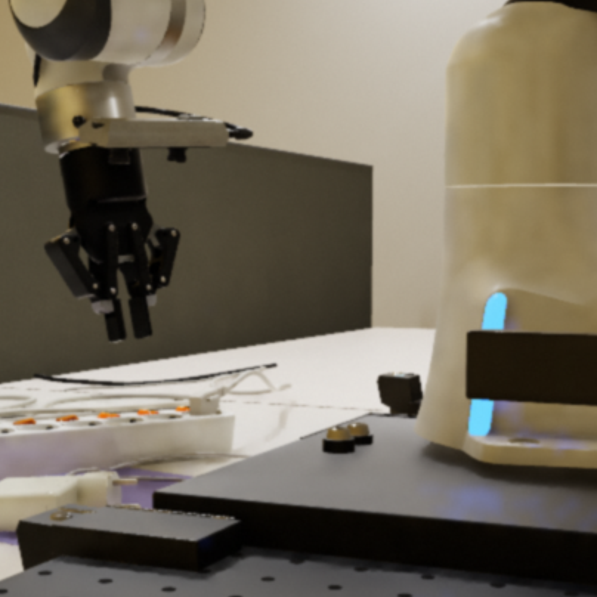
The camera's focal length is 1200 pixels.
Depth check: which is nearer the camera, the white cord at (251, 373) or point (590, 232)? point (590, 232)
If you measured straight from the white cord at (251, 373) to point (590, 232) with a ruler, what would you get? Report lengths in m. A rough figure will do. 0.7 m
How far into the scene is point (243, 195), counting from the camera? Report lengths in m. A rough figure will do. 2.4 m
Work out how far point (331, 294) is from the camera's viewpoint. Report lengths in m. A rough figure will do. 2.8 m
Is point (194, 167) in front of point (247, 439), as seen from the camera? no
